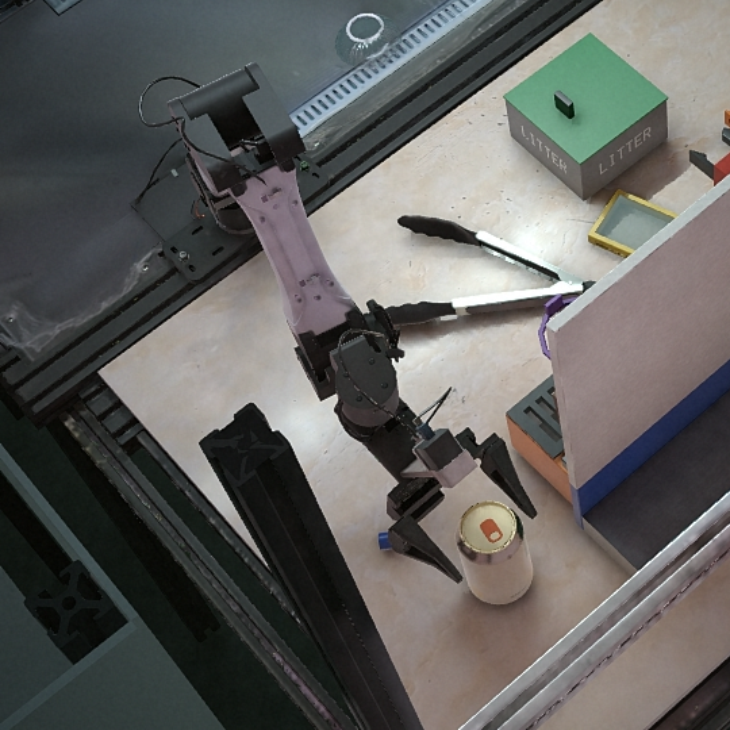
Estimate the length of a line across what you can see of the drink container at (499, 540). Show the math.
True size ≈ 6.5 cm
Edge pixels: (461, 560), (527, 544)
Size in the image = sqrt((527 - 461)^2 + (560 - 544)^2) = 68 px
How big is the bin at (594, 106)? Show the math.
True size ≈ 15.5 cm
Edge pixels: (533, 156), (641, 74)
Size in the image = sqrt((641 - 533)^2 + (156 - 74)^2) = 136 px
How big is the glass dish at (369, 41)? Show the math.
True size ≈ 8.0 cm
Edge pixels: (335, 41), (401, 41)
Size in the image = 401 - 335 = 66 px
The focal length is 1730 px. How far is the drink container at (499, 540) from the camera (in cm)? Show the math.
Distance = focal length * true size / size in the image = 1730 * 6.5 / 68 = 165.4 cm
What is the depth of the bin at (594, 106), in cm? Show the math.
Distance = focal length * true size / size in the image = 1730 * 15.5 / 136 = 197.2 cm
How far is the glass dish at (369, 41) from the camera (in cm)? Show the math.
Distance = focal length * true size / size in the image = 1730 * 8.0 / 66 = 209.7 cm
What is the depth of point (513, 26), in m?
2.105
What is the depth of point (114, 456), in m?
1.878
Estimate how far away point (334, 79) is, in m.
2.076
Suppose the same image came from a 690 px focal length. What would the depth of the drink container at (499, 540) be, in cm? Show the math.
Distance = focal length * true size / size in the image = 690 * 6.5 / 68 = 66.0 cm
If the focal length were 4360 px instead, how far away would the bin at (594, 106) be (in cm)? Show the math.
Distance = focal length * true size / size in the image = 4360 * 15.5 / 136 = 496.9 cm
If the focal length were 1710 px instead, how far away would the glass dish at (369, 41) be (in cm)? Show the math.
Distance = focal length * true size / size in the image = 1710 * 8.0 / 66 = 207.3 cm
